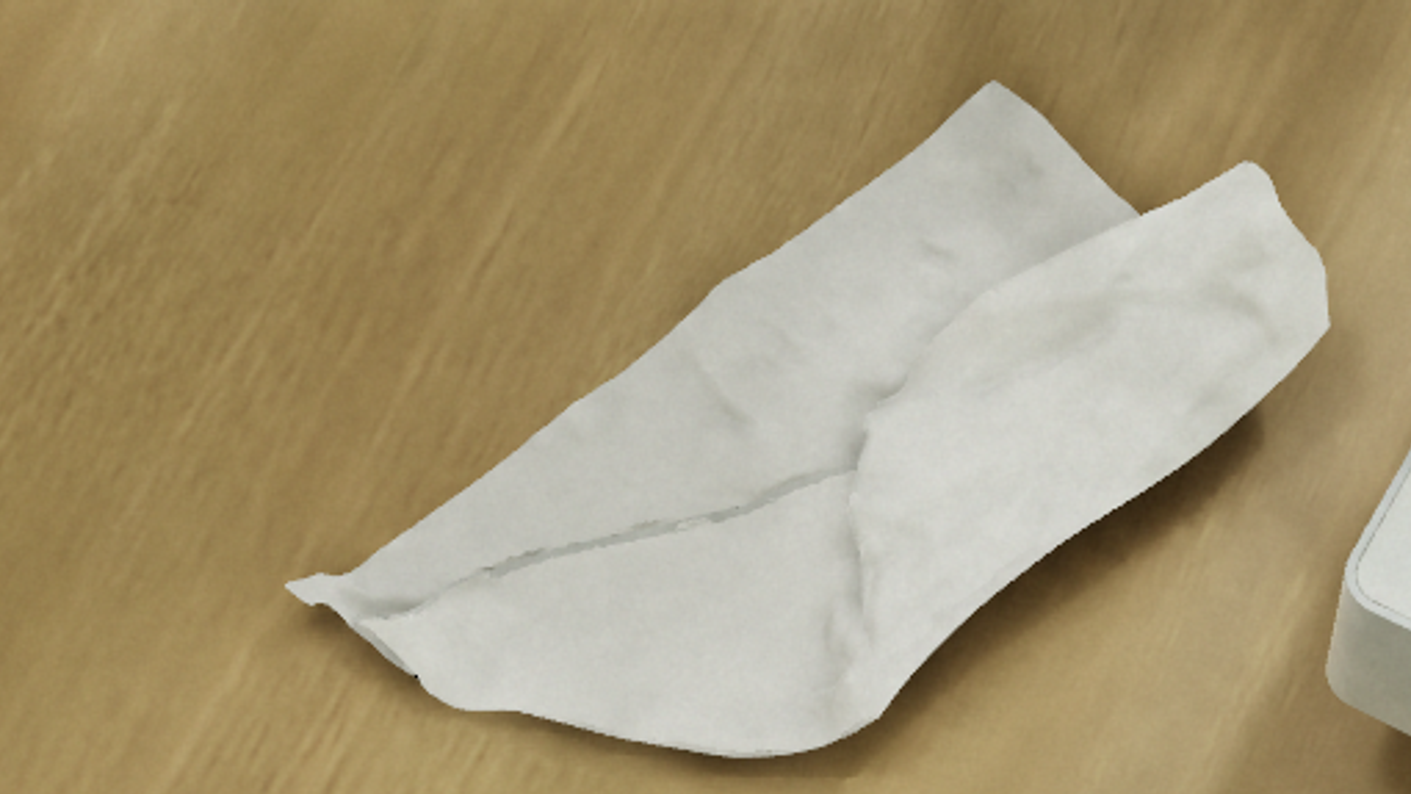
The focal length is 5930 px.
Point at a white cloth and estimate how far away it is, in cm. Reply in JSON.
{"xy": [897, 397], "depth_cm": 120.1}
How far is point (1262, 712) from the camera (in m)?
1.17
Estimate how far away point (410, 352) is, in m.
1.21
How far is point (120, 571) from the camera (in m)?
1.19
